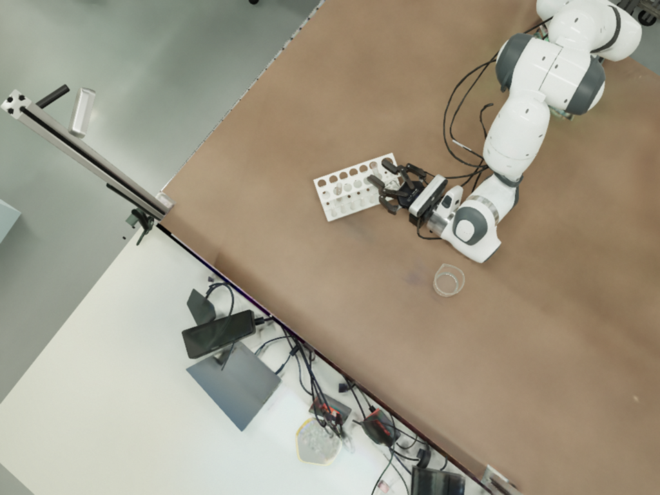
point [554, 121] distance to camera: 6ft
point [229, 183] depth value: 6ft
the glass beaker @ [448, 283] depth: 6ft
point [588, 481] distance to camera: 6ft
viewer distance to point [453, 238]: 6ft
